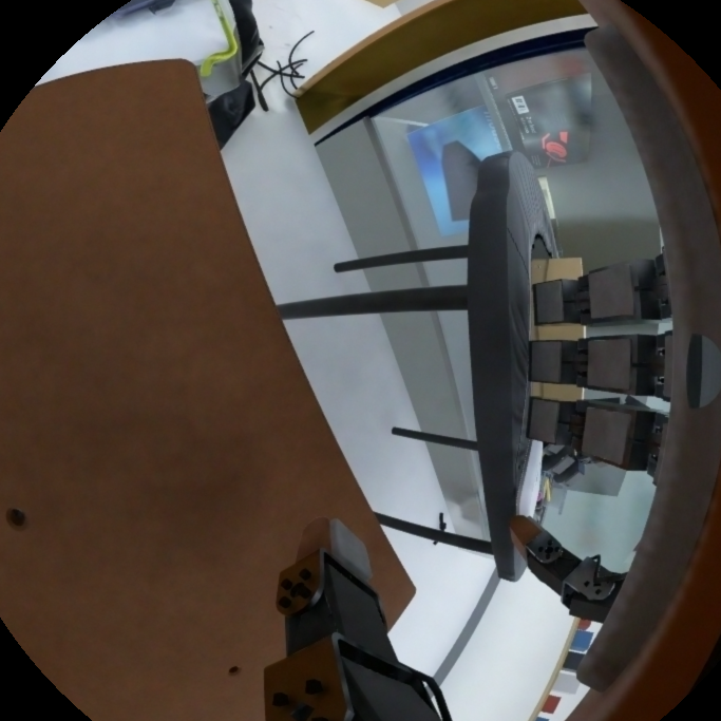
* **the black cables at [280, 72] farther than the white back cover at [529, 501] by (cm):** 26
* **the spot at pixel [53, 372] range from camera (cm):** 9
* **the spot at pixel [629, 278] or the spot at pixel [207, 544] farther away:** spot at pixel [207, 544]
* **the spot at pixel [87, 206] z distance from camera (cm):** 9
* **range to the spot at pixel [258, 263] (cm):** 17
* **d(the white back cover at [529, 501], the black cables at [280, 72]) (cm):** 84
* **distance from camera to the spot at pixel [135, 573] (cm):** 10
